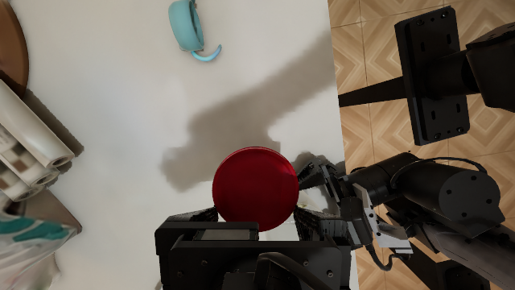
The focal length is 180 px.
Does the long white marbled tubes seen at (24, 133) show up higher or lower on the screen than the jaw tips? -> higher
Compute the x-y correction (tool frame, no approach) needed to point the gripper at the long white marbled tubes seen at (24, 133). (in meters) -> 0.349 left / 0.086 up
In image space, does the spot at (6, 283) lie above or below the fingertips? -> below
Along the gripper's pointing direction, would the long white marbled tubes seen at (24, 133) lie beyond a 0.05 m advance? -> yes
